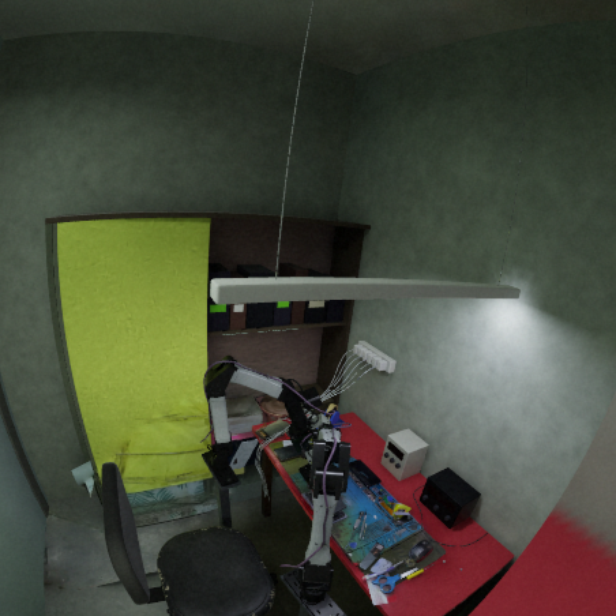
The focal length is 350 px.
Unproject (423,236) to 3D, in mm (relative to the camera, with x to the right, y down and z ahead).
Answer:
(438, -282, 1275)

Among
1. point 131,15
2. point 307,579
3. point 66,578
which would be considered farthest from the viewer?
point 66,578

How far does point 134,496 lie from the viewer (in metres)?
1.381

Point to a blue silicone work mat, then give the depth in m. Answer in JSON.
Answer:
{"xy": [371, 537], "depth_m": 0.947}

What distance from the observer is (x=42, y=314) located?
1246 millimetres

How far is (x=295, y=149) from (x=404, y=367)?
3.729 feet

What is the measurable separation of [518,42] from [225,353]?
1.831 meters

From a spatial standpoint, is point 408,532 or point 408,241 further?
point 408,241

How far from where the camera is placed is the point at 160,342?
4.197 ft

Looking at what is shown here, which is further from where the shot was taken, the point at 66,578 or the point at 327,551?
the point at 66,578

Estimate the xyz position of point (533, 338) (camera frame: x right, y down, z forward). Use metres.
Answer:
(0.664, 0.076, 0.875)

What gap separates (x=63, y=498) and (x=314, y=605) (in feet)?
5.515

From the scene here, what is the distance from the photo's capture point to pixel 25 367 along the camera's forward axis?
4.090 ft

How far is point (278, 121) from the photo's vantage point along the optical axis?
150.0 centimetres

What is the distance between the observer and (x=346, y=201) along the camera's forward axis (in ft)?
5.648

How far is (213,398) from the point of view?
1077 mm

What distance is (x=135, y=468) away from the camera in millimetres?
1350

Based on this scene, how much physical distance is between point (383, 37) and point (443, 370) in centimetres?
136.7
